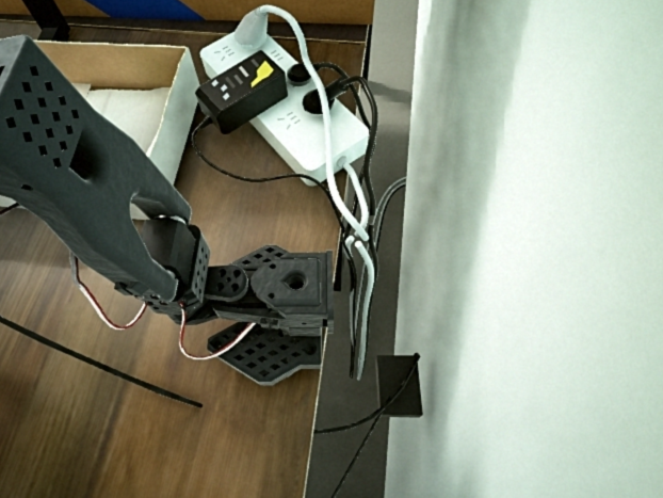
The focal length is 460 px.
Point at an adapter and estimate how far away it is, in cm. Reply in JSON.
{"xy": [254, 91], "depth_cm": 43.2}
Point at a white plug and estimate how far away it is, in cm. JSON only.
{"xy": [245, 37], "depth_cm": 48.4}
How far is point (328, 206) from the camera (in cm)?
43.8
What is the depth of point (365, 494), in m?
0.98
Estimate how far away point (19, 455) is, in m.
0.36
